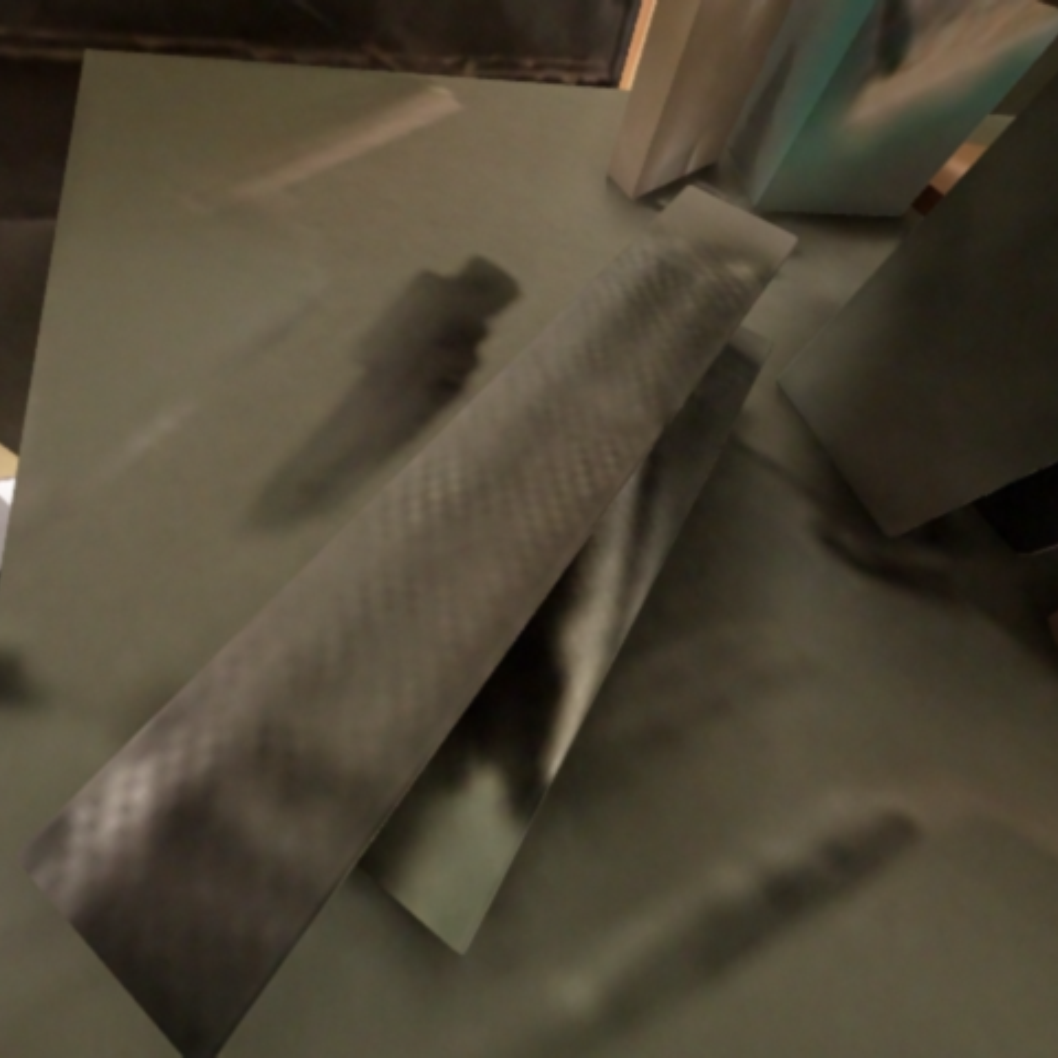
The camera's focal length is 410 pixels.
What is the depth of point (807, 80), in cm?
19.1
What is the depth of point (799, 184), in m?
0.214
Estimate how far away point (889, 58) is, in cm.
17.6
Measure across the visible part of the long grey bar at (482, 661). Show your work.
True size ≈ 13.6 cm
Endpoints: (139, 1004), (744, 401)
Size in the image = √((744 − 139)² + (1004 − 401)²) = 854 px
